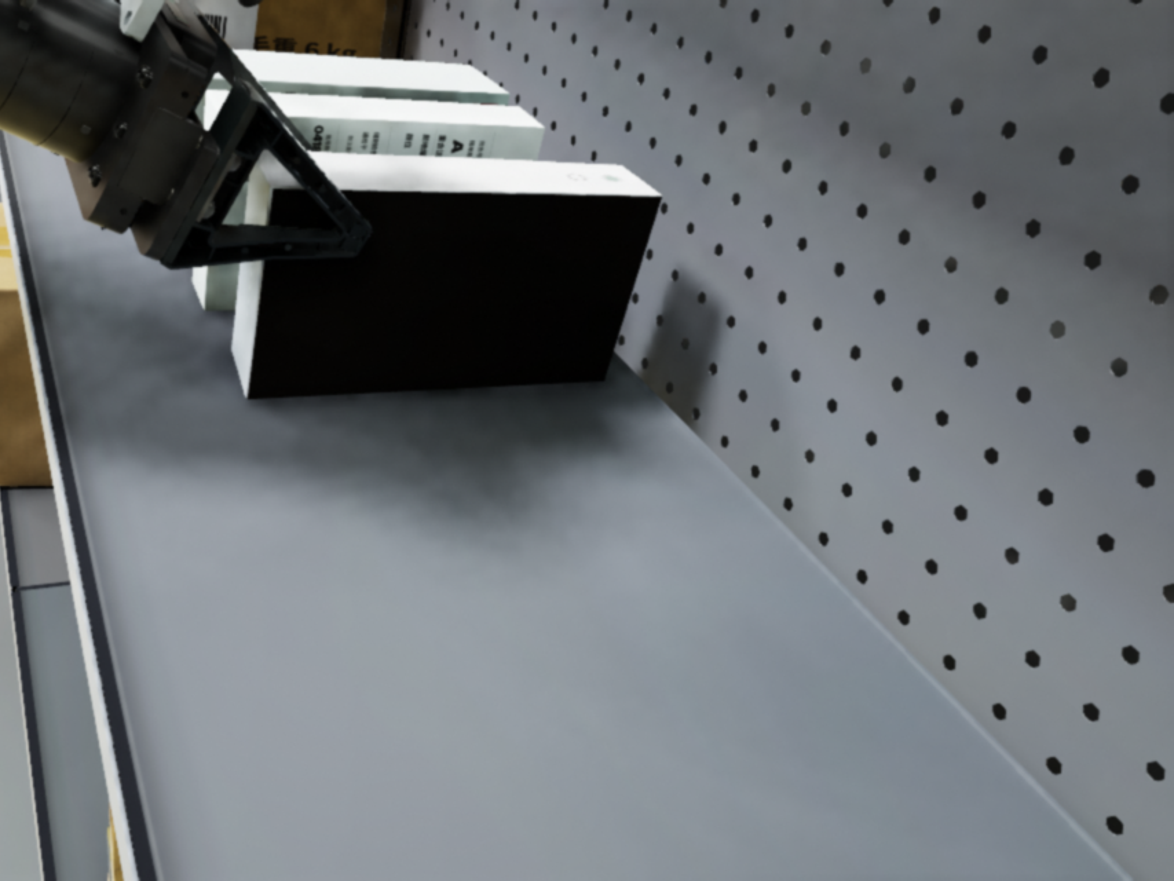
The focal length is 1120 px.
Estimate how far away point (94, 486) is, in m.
0.405
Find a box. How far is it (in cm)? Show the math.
Location: (476, 302)
Opposite edges: (239, 273), (632, 289)
Size in pixels = sqrt((632 - 239)**2 + (289 - 273)**2) = 393 px
True size ~ 17.8 cm
Depth = focal length * true size / size in pixels = 1120 * 17.8 / 393 = 50.7 cm
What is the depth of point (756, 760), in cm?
34.8
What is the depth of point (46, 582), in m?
1.010
